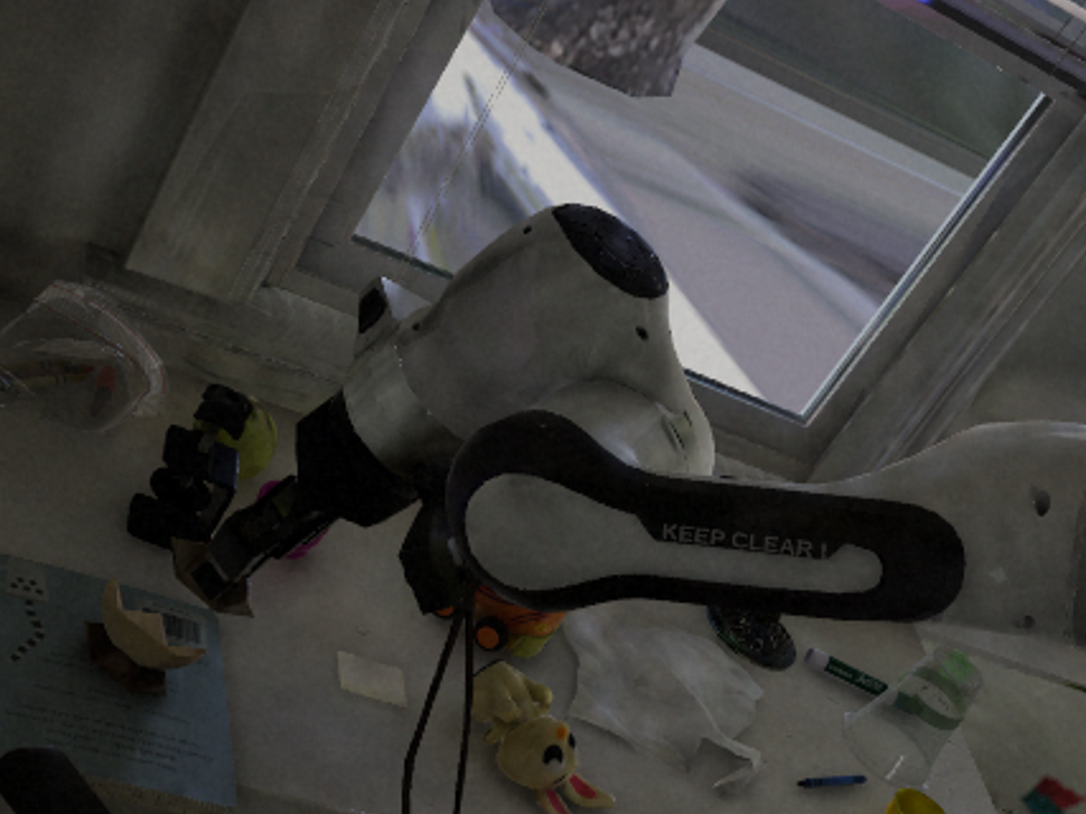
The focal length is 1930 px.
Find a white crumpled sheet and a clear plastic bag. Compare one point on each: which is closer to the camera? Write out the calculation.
White crumpled sheet: at (621, 675), depth: about 154.4 cm
Clear plastic bag: at (110, 382), depth: about 135.0 cm
Compare the depths: 135.0 < 154.4
Answer: clear plastic bag
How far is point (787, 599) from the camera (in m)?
0.926
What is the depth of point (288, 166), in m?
1.421
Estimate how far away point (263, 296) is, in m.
1.526
